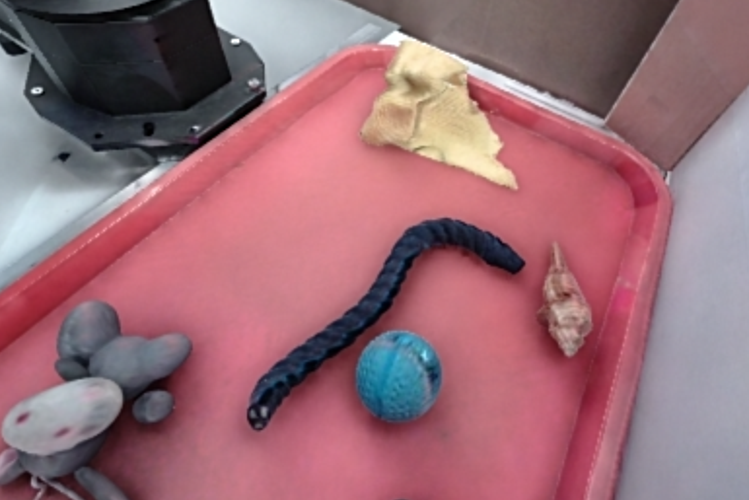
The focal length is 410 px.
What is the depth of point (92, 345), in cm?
18.3
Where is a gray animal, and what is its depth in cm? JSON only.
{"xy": [94, 382], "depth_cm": 16.9}
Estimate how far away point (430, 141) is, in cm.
32.7
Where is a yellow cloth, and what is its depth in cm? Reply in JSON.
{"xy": [438, 107], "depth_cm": 32.8}
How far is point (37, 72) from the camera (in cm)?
29.6
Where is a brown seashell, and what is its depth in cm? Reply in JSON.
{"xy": [572, 308], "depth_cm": 22.0}
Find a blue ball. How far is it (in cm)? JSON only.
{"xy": [382, 368], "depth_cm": 18.4}
